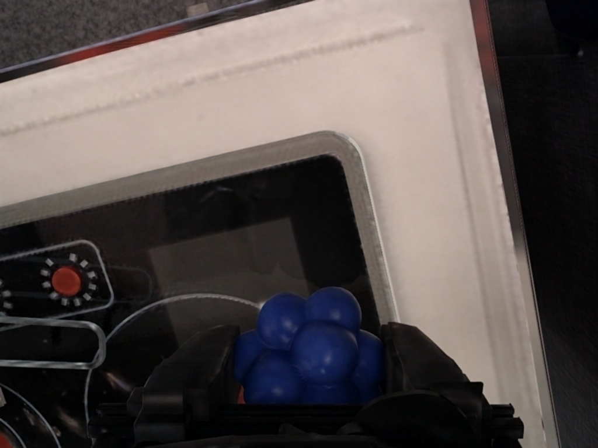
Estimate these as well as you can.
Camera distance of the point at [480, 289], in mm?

Close to 239 millimeters.

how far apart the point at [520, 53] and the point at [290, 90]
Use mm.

approx 272 millimeters

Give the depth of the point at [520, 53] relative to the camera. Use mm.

432 millimeters from the camera.

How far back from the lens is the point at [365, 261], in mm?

About 234 millimeters.

